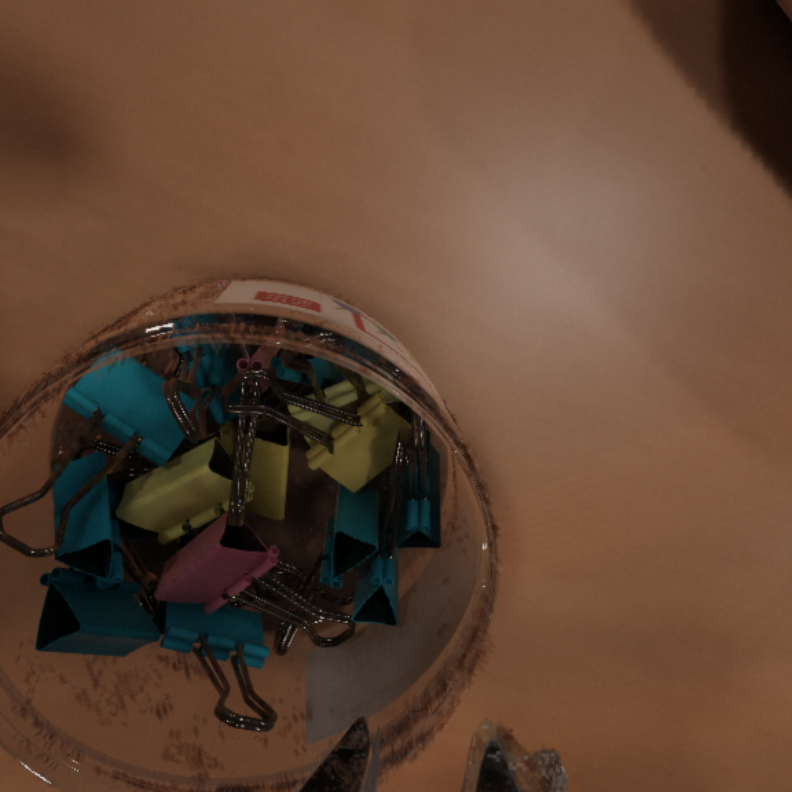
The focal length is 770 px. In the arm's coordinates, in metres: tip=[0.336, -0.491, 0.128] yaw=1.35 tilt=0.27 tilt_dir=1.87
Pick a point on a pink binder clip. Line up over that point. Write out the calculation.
Pink binder clip: pixel (237, 484)
Spot straight below the gripper: (366, 480)
Gap right in the picture: about -0.030 m
Gap up in the picture: about 0.011 m
Picture right, in the arm's axes = (cos(yaw), sin(yaw)) = (cos(1.35), sin(1.35)) = (0.219, 0.976)
Picture up, in the arm's axes = (-sin(yaw), cos(yaw)) = (-0.976, 0.219)
Move = gap right * picture right + gap up * picture up = -0.030 * (0.219, 0.976) + 0.011 * (-0.976, 0.219) = (-0.017, -0.027) m
Target = tip + move = (0.336, -0.491) + (-0.017, -0.027) = (0.319, -0.518) m
Length of the move = sqrt((-0.017)^2 + (-0.027)^2) = 0.032 m
Already lined up (within 0.02 m)? 0.032 >= 0.02, so no
